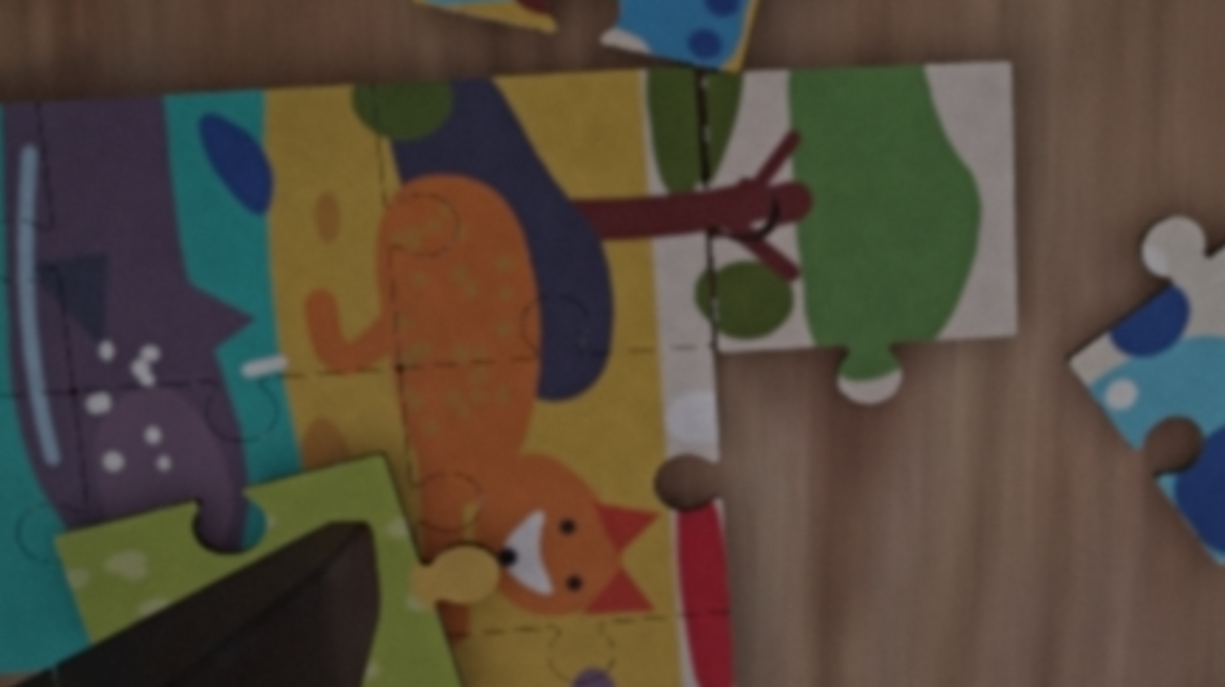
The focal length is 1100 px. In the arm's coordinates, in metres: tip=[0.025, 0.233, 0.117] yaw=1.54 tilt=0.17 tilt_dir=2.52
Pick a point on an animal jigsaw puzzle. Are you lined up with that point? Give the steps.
Animal jigsaw puzzle: pixel (221, 218)
Where the gripper would land: (700, 365)
Offset right in the image ≈ -0.084 m
Offset up in the image ≈ 0.030 m
Image right, in the arm's axes = (cos(yaw), sin(yaw)) = (cos(1.54), sin(1.54)) = (0.031, 1.000)
Image up, in the arm's axes = (-sin(yaw), cos(yaw)) = (-1.000, 0.031)
Move = offset right · image right + offset up · image up = -0.084 · (0.031, 1.000) + 0.030 · (-1.000, 0.031) = (-0.033, -0.083) m
Goal = tip + move = (0.025, 0.233) + (-0.033, -0.083) = (-0.008, 0.150) m
Length of the move = √((-0.033)² + (-0.083)²) = 0.089 m
Lined up (within 0.02 m)? 0.089 ≥ 0.02, so no
